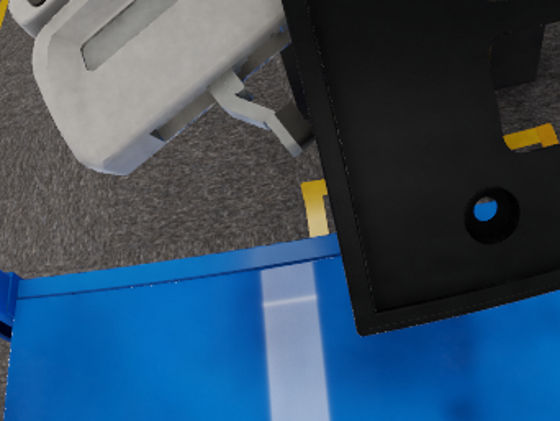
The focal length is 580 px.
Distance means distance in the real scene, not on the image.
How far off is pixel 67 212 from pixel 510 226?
1.49 m

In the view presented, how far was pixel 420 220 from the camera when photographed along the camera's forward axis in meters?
0.24

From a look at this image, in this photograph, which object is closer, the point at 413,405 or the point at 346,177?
the point at 346,177

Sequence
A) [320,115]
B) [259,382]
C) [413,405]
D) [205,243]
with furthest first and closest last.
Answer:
[205,243]
[259,382]
[413,405]
[320,115]

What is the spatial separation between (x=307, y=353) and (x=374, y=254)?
9.03 inches

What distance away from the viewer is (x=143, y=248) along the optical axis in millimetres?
1463

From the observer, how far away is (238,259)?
0.50 metres

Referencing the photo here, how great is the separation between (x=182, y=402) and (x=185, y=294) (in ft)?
0.31

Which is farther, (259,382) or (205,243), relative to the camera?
(205,243)

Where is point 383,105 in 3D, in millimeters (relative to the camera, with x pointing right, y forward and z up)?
(42, 227, 41)

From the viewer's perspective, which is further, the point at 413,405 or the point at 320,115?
the point at 413,405

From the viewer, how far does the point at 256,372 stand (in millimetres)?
453

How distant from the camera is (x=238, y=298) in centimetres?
48.5

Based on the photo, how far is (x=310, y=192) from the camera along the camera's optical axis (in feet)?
4.71

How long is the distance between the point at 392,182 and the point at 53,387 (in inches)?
15.13

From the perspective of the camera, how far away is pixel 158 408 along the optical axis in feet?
1.49

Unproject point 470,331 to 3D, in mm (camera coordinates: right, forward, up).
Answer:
(148, 432, -95)

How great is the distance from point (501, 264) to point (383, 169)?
68 mm

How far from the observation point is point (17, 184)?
1654mm

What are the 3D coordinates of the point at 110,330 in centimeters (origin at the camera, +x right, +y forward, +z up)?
(-14.7, 49.4, -10.8)

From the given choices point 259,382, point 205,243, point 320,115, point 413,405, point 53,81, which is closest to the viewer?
point 320,115

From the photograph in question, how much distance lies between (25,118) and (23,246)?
1.588 ft

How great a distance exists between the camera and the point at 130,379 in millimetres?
470
